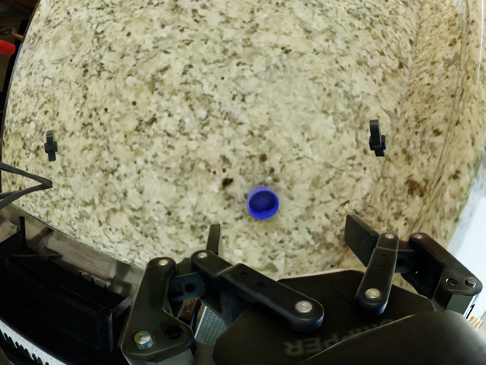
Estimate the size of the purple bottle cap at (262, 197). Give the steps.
Actual size ≈ 3.2 cm
Opposite edges: (262, 186), (262, 219)
Size in the image = 219 - 186 = 33 px
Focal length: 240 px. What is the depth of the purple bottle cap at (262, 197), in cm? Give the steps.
Depth = focal length * actual size / size in the image = 240 * 3.2 / 33 = 23.3 cm
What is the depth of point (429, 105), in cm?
17.2
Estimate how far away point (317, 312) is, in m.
0.062
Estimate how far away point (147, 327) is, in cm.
6.2
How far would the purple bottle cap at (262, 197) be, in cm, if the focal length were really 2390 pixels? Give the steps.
Depth = focal length * actual size / size in the image = 2390 * 3.2 / 33 = 231.8 cm
